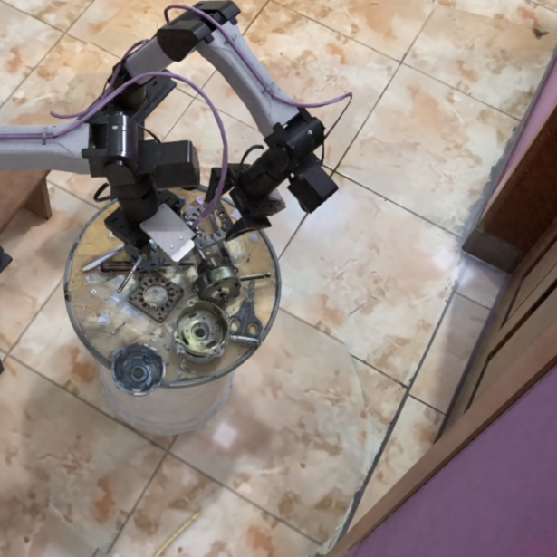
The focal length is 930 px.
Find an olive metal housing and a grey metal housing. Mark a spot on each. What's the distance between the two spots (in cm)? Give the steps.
Olive metal housing: at (212, 316), depth ≈ 159.9 cm
Grey metal housing: at (135, 350), depth ≈ 158.1 cm
Gap in the image plane ≈ 14.2 cm
Depth gap = 159.9 - 158.1 = 1.8 cm
Straight-line distance = sqrt(gap in the image plane^2 + depth gap^2) = sqrt(14.2^2 + 1.8^2) = 14.3 cm
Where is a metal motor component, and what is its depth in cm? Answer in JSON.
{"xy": [213, 276], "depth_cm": 158.4}
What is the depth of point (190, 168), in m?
1.277
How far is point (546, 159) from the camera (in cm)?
186.6
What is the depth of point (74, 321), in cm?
161.0
